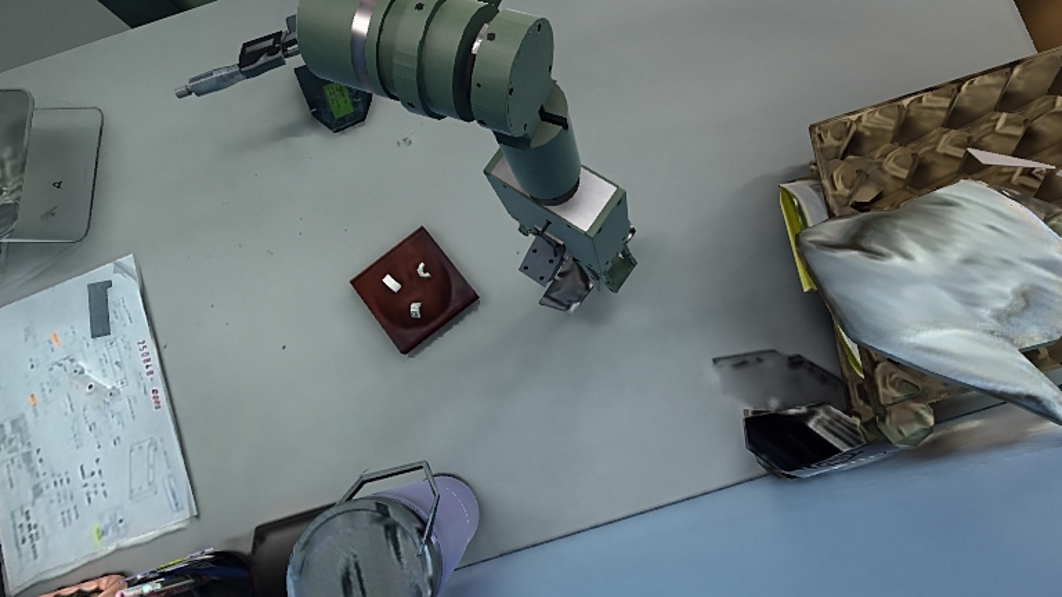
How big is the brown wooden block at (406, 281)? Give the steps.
Real span ≈ 10.5 cm
Edge pixels: (384, 252), (442, 327)
Span in pixels = √((442 - 384)² + (327 - 252)²) = 95 px
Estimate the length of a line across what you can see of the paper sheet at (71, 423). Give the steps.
Real span ≈ 30.5 cm
Edge pixels: (38, 293), (103, 548)
Span in pixels = √((103 - 38)² + (548 - 293)²) = 263 px
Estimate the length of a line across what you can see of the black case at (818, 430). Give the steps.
Real span ≈ 6.6 cm
Edge pixels: (813, 403), (827, 470)
Span in pixels = √((827 - 813)² + (470 - 403)²) = 68 px
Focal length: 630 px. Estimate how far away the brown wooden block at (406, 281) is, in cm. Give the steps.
Distance from the camera = focal length · real span / span in pixels = 630 · 10.5 / 95 = 69.6 cm
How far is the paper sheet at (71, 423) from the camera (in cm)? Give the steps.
Distance from the camera = focal length · real span / span in pixels = 630 · 30.5 / 263 = 73.1 cm
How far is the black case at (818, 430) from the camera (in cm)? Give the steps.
Distance from the camera = focal length · real span / span in pixels = 630 · 6.6 / 68 = 61.1 cm
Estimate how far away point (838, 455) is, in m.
0.58
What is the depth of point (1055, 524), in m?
0.31
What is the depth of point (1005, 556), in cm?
29.2
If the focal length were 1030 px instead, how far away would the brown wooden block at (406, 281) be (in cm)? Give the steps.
Distance from the camera = focal length · real span / span in pixels = 1030 · 10.5 / 95 = 113.8 cm
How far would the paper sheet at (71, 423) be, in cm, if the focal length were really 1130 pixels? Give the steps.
Distance from the camera = focal length · real span / span in pixels = 1130 · 30.5 / 263 = 131.0 cm
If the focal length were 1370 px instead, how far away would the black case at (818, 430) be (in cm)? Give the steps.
Distance from the camera = focal length · real span / span in pixels = 1370 · 6.6 / 68 = 133.0 cm
